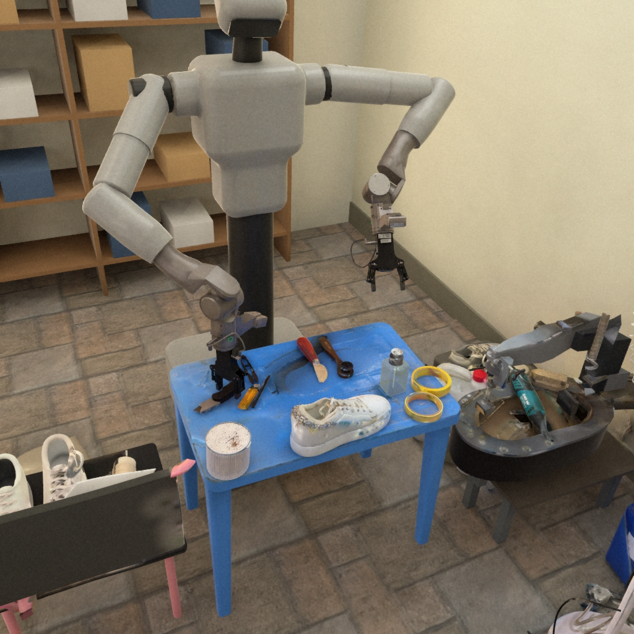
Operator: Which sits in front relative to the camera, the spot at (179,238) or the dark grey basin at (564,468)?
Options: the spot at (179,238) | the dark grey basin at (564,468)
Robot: the dark grey basin at (564,468)
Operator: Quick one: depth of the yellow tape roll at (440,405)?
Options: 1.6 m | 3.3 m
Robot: 1.6 m
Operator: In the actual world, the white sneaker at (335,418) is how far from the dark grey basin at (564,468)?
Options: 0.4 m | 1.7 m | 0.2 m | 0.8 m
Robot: 0.8 m
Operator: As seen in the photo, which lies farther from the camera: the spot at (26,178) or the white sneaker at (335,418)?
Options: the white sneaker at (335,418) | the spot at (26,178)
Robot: the spot at (26,178)
